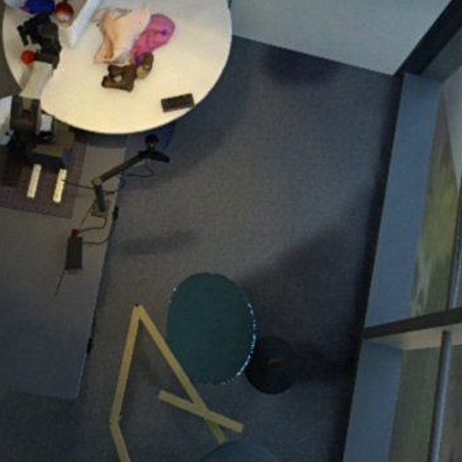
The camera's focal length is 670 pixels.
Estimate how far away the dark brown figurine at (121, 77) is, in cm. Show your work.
True size ≈ 20.9 cm
Endpoints: (101, 84), (152, 67)
Apparent size = sqrt((152 - 101)^2 + (84 - 67)^2) = 54 px
Distance from the camera = focal length * true size / apparent size = 670 * 20.9 / 54 = 259.3 cm
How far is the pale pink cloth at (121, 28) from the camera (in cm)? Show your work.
True size ≈ 22.2 cm
Endpoints: (120, 8), (124, 62)
Apparent size = sqrt((124 - 120)^2 + (62 - 8)^2) = 54 px
Distance from the camera = focal length * true size / apparent size = 670 * 22.2 / 54 = 275.4 cm
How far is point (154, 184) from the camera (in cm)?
366.5
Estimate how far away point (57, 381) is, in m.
2.48
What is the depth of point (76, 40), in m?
2.70
